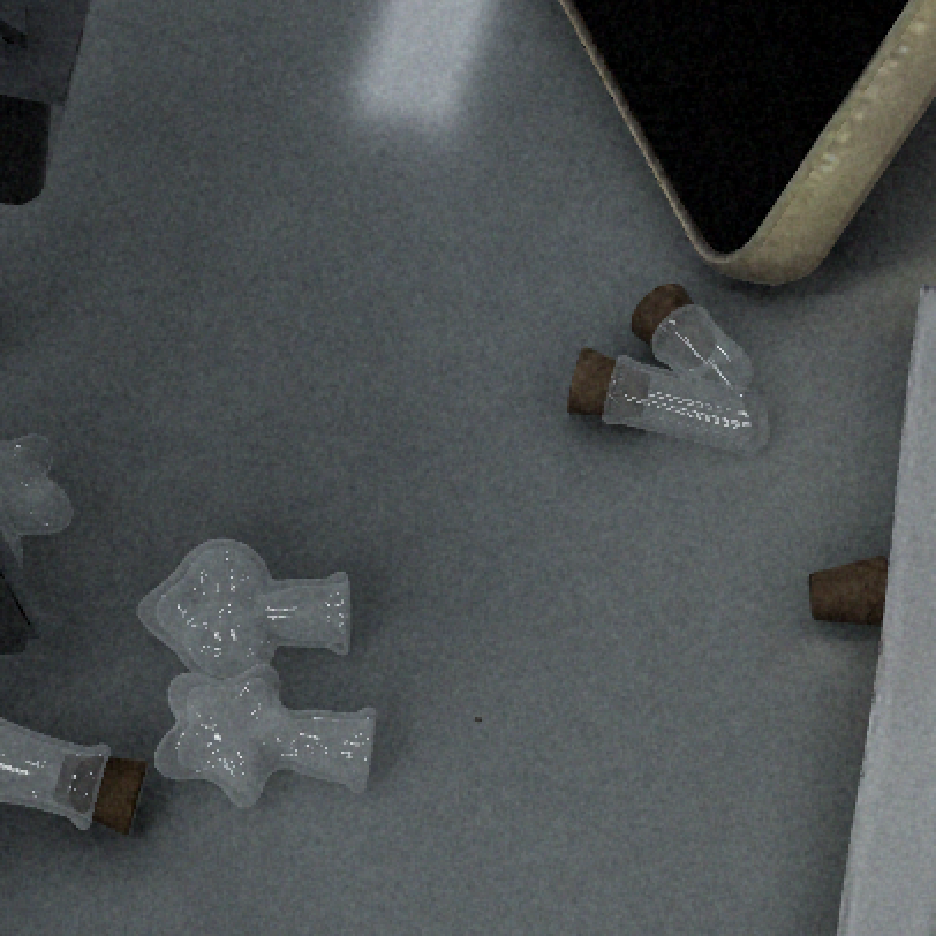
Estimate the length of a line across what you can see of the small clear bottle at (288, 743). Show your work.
Real span ≈ 2.3 cm
Endpoints: (177, 720), (370, 761)
Span in the image = sqrt((370 - 177)^2 + (761 - 720)^2) = 197 px
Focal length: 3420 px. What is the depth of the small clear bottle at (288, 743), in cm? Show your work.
Distance = focal length * real span / span in the image = 3420 * 2.3 / 197 = 39.9 cm
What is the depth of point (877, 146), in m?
0.45
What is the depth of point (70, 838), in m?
0.40
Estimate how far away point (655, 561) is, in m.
0.43
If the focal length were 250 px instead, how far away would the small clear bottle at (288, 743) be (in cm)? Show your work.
Distance = focal length * real span / span in the image = 250 * 2.3 / 197 = 2.9 cm
